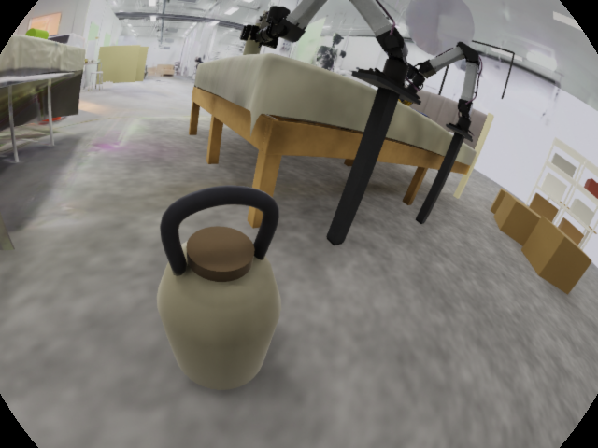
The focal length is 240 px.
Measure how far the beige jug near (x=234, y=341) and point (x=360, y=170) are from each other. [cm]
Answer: approximately 52.7 centimetres
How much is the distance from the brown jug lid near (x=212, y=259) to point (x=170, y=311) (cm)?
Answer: approximately 7.6 centimetres
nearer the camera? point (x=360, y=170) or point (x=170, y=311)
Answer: point (x=170, y=311)
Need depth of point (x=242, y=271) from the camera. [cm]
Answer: approximately 22.3 centimetres
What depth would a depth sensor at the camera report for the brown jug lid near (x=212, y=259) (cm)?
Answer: approximately 21.5 centimetres
